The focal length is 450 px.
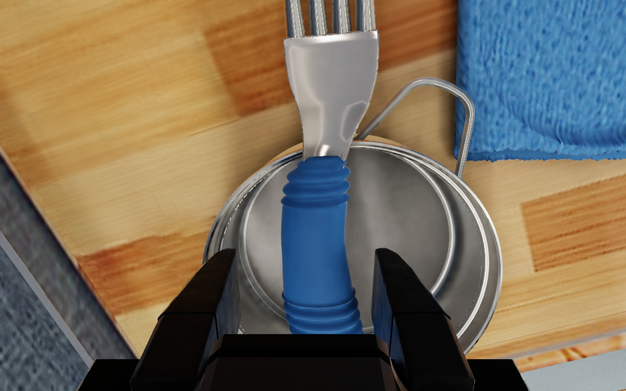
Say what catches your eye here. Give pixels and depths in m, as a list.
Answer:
- fork (310, 269): 0.140 m

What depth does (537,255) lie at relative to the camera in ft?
0.590

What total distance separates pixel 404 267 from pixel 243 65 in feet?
0.288

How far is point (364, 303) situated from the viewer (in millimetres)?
188

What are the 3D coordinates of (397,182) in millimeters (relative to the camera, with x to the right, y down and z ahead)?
(32, -5, 169)

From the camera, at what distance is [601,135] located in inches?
6.25

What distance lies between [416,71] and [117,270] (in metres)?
0.142

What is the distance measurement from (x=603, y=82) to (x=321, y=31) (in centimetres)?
10.1

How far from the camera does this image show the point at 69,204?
177 millimetres

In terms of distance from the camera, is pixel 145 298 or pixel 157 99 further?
pixel 145 298

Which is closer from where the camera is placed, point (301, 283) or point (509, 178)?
point (301, 283)

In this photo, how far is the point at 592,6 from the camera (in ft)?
0.467

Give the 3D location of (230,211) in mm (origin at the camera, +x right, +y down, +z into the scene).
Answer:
(-27, 5, 149)

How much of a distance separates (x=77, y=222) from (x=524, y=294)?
185 millimetres

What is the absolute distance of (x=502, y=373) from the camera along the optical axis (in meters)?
0.104

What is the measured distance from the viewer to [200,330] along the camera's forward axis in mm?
103

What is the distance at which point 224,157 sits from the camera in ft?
0.552

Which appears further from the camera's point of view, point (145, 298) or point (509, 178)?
point (145, 298)
